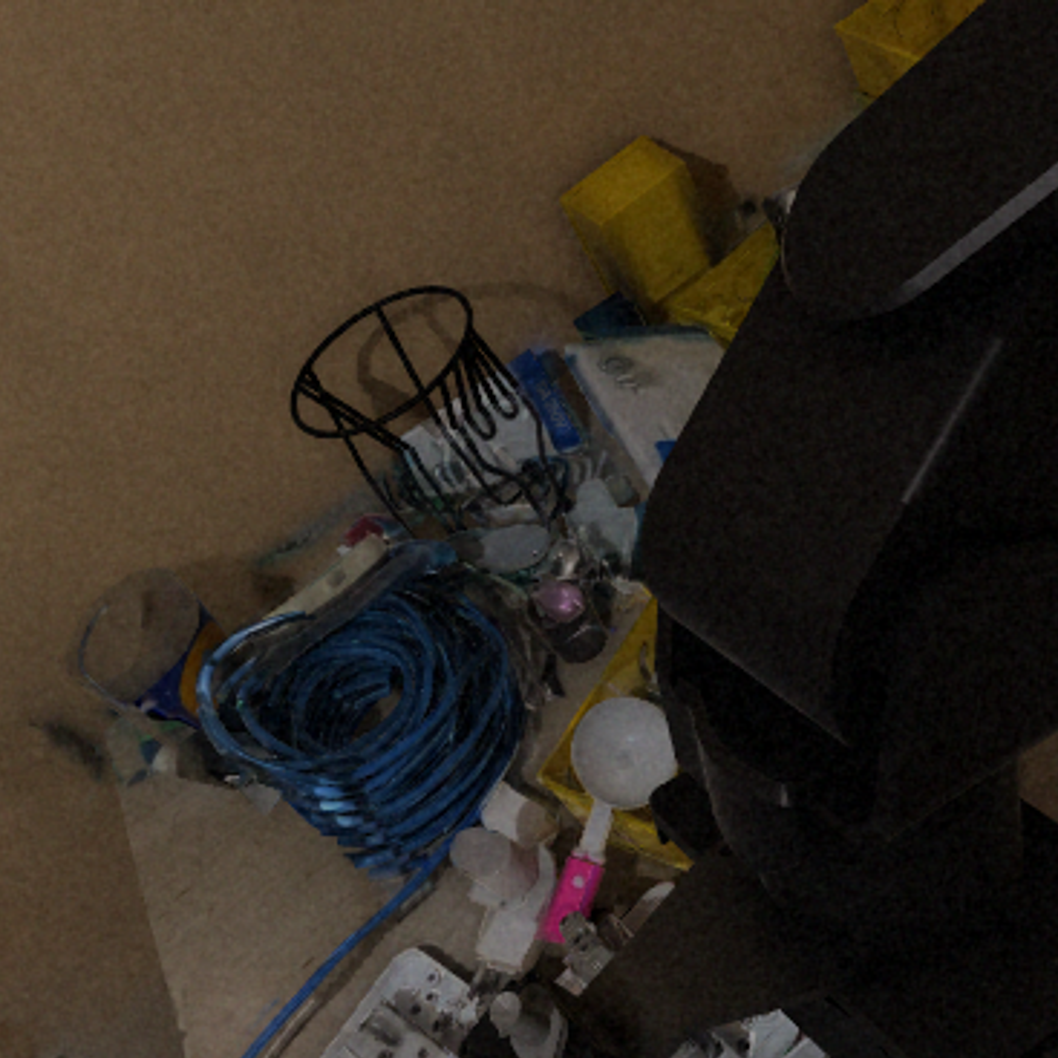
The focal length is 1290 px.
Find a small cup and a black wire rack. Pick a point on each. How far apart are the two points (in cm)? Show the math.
Small cup: at (563, 609), depth ≈ 60.7 cm
Black wire rack: at (474, 353), depth ≈ 61.1 cm
Gap across the image ≈ 12.8 cm
Depth gap = 61.1 − 60.7 = 0.4 cm
Total distance = √(gap across the image² + depth gap²) = √(12.8² + 0.4²) = 12.8 cm
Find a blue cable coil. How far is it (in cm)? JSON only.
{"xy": [442, 765], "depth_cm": 56.7}
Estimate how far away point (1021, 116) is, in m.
0.200
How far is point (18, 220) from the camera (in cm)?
62.4
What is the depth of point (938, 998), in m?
0.259
